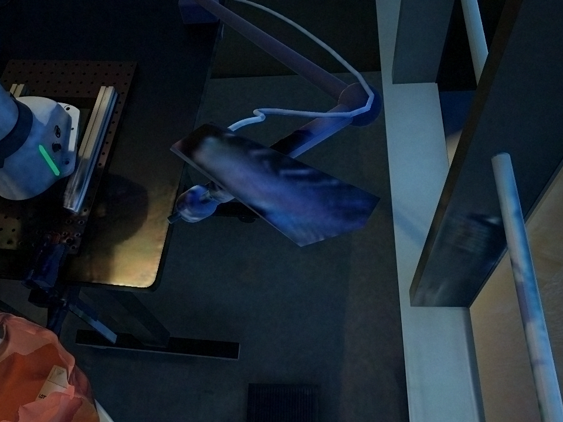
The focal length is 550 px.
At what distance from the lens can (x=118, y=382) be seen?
183.8cm

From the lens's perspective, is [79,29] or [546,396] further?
[79,29]

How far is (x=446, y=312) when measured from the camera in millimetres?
1851

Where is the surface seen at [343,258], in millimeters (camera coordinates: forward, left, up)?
(1988, -225, -173)

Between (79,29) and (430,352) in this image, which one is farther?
(430,352)

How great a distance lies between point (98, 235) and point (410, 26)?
5.038ft

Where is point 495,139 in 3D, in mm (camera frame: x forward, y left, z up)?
(1035, -400, 134)

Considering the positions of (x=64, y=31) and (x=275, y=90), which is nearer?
(x=64, y=31)

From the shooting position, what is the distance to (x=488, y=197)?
122.3 centimetres

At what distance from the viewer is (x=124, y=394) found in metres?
1.82

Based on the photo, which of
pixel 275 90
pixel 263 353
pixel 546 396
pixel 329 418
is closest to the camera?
pixel 546 396

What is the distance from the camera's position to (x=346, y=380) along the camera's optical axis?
1781 mm

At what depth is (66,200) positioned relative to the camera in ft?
3.24

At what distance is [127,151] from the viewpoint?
1.08 m

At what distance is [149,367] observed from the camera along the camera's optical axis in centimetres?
185.5

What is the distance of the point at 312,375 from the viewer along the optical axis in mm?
1798

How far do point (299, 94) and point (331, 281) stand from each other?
0.87 m

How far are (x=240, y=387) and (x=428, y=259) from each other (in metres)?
0.75

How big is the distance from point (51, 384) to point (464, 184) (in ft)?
2.88

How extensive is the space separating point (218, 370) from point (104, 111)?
1.06 metres

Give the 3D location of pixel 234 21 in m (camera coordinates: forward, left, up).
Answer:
(0.971, 0.084, 0.336)

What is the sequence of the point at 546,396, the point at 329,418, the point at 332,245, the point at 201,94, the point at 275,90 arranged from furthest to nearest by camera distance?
the point at 275,90, the point at 332,245, the point at 329,418, the point at 201,94, the point at 546,396

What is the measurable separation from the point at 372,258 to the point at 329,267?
0.508 feet
